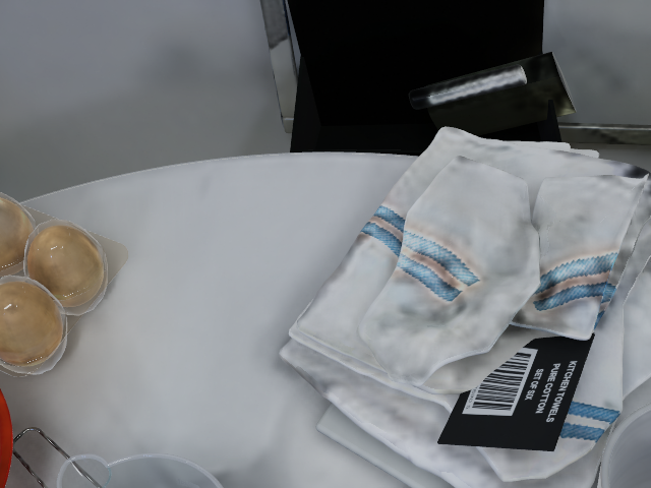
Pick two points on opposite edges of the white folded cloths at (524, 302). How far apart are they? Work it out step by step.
Actual size ≈ 10.9 cm
Opposite edges: (397, 260), (593, 325)
Size in the image = √((593 − 397)² + (325 − 260)²) = 206 px
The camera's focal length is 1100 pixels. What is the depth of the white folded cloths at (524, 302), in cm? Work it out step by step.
Distance from the camera = focal length × actual size ÷ size in the image = 1100 × 10.9 ÷ 206 = 58.2 cm
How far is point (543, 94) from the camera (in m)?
0.84
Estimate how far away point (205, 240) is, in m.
0.68
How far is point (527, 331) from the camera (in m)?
0.55
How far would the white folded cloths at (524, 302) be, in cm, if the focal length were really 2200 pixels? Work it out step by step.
Distance from the camera = focal length × actual size ÷ size in the image = 2200 × 10.9 ÷ 206 = 116.4 cm
